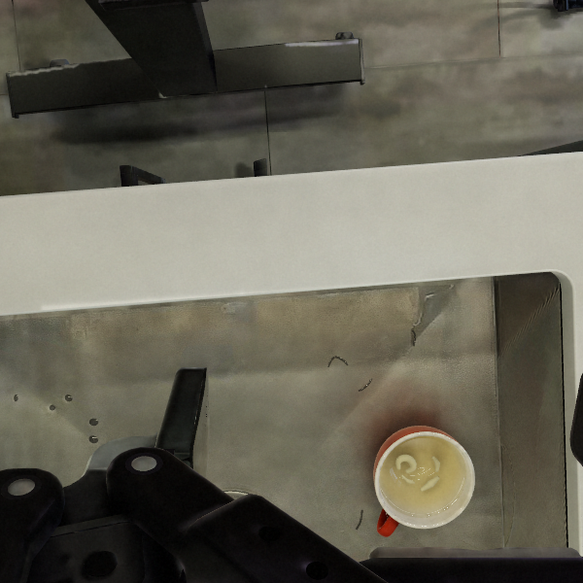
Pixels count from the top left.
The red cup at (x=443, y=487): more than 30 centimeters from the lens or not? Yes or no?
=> Yes.
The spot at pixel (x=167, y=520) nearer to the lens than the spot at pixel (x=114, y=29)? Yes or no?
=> Yes.
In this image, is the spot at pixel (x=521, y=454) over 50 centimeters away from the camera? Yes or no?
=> Yes.
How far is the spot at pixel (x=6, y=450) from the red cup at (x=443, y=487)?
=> Approx. 43 centimeters.
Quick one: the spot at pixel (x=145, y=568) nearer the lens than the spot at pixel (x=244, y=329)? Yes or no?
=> Yes.
